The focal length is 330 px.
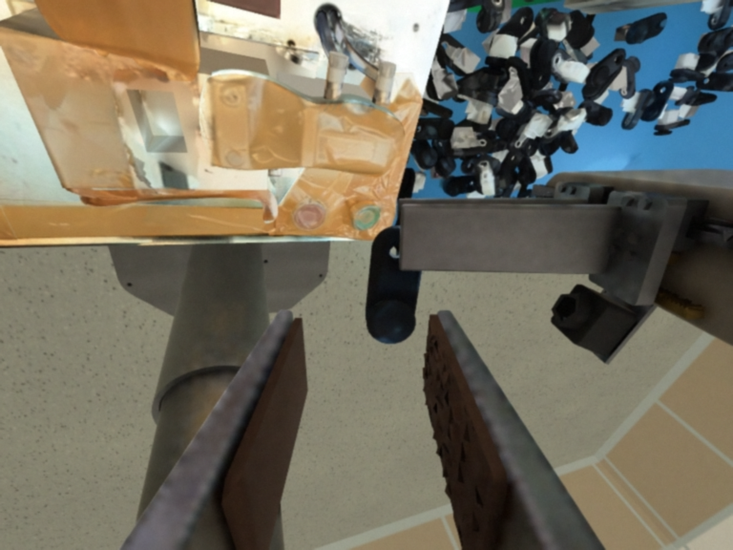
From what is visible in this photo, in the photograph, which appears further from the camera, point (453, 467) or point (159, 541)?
point (453, 467)

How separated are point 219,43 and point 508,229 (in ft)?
0.599

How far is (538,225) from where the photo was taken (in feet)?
0.415

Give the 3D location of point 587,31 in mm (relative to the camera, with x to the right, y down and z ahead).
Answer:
(230, -253, 340)

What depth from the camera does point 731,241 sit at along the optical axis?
0.094 meters

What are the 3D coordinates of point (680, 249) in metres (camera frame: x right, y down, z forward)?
(0.105, -0.008, 0.109)

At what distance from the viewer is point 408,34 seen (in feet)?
0.686

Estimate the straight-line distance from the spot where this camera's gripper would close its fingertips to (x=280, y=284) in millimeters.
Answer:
990

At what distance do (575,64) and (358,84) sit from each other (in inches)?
11.66

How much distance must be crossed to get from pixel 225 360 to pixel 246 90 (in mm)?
354

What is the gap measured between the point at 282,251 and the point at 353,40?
82.3 cm

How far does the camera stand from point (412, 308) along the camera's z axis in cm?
15.0

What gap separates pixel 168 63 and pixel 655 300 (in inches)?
8.32

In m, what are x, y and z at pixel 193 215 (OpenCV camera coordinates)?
(-0.134, -0.046, 0.253)

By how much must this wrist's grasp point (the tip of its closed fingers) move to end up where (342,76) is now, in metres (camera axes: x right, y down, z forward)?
(-0.011, -0.119, 0.066)

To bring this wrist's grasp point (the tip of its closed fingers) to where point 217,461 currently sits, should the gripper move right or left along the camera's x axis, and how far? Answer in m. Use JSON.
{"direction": "left", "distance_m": 0.020}

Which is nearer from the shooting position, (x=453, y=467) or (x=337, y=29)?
(x=453, y=467)

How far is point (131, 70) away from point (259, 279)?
1.704 ft

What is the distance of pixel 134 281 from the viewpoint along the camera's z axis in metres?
0.896

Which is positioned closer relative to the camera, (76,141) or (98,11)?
(98,11)

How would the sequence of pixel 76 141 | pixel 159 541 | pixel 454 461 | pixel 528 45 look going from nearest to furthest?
pixel 159 541 → pixel 454 461 → pixel 76 141 → pixel 528 45

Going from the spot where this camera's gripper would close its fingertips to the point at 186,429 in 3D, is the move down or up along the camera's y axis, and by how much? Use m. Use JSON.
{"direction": "down", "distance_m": 0.142}

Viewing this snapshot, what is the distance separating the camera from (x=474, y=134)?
1.197ft

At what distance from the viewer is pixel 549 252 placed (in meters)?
0.130

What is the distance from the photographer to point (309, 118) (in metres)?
0.161

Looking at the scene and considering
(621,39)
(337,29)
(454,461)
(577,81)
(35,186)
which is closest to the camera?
(454,461)

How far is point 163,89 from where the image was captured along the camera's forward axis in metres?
0.144
